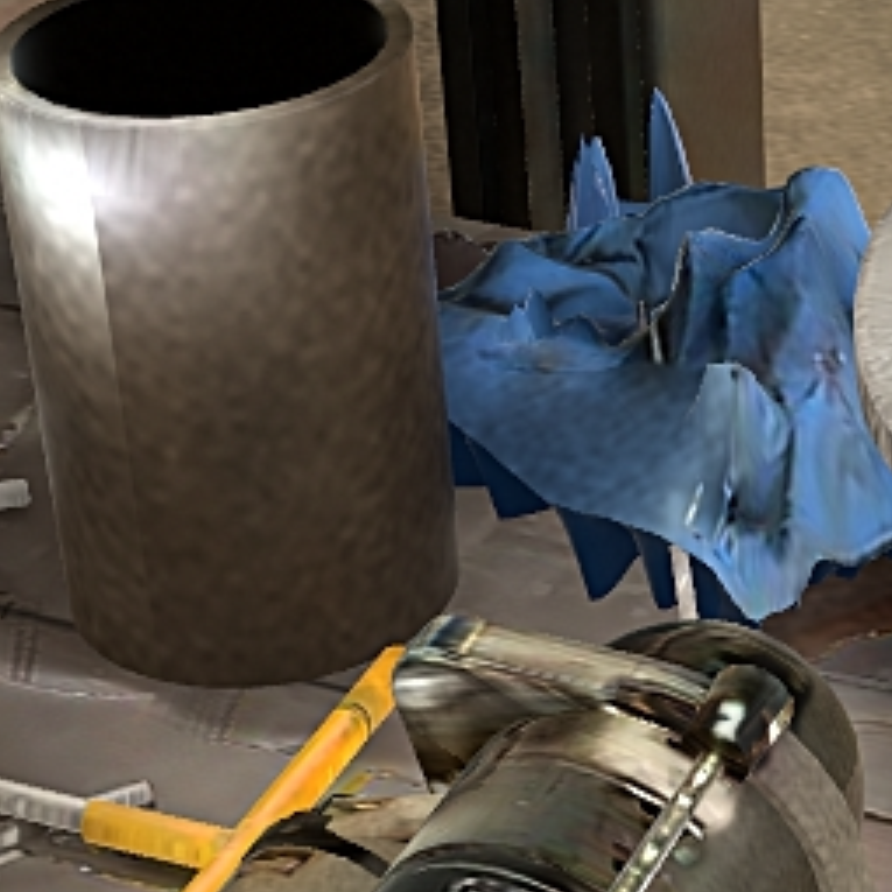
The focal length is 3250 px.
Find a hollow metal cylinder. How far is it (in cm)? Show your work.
Location: (225, 487)
Opposite edges: (28, 354), (437, 296)
Size in pixels = sqrt((437 - 28)**2 + (354 - 296)**2) = 413 px
Physical size ~ 9.3 cm
Depth = focal length * physical size / size in pixels = 3250 * 9.3 / 413 = 73.2 cm
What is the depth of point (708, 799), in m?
0.58
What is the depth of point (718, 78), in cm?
134.0
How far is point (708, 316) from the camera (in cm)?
76.8
